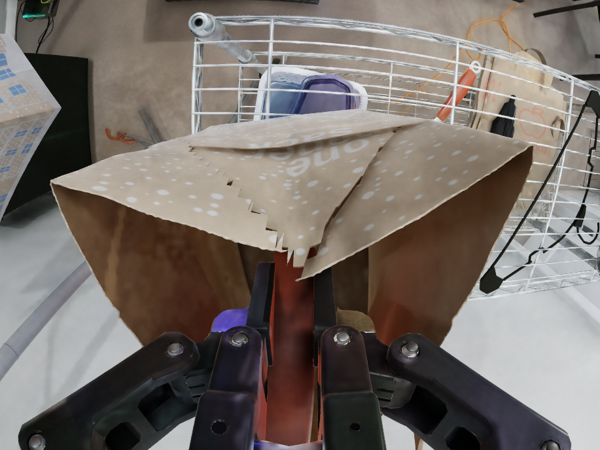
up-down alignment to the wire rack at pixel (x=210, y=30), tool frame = Up by 14.4 centimeters.
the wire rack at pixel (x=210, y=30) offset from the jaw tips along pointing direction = 26.9 centimeters.
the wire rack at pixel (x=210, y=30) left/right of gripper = Left.
